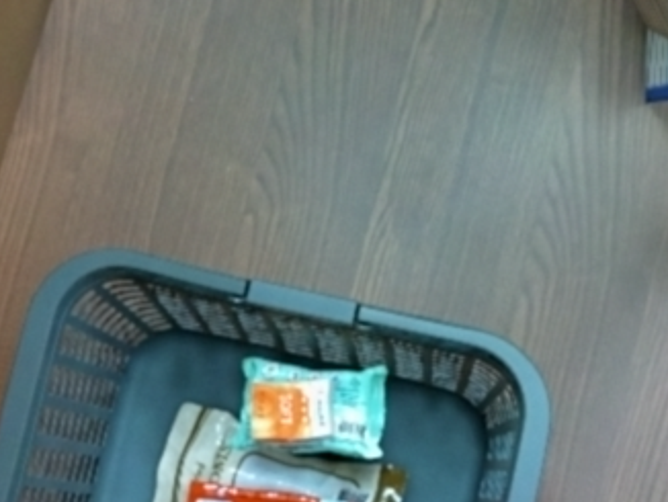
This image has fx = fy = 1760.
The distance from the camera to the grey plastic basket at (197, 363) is 170 cm.
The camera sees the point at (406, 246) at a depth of 173 cm.
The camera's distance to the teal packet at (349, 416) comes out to 157 cm.
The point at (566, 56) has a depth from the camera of 174 cm.
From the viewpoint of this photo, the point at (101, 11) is 178 cm away.
